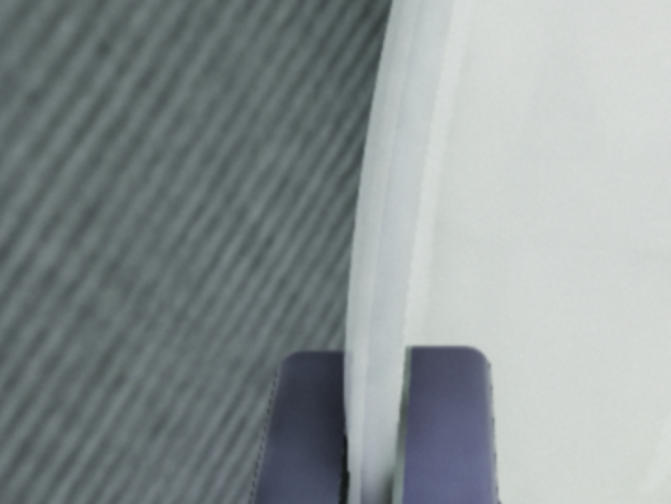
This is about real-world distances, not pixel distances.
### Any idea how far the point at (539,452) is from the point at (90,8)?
Straight line: 76 mm.

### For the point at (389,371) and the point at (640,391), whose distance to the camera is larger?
Farther: the point at (640,391)

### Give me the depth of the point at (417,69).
It's about 82 mm away.

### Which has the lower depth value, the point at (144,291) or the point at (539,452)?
The point at (144,291).

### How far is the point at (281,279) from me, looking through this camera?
138 mm from the camera.

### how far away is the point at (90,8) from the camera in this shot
It's roughly 110 mm from the lens.

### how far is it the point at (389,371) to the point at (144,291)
roughly 44 mm

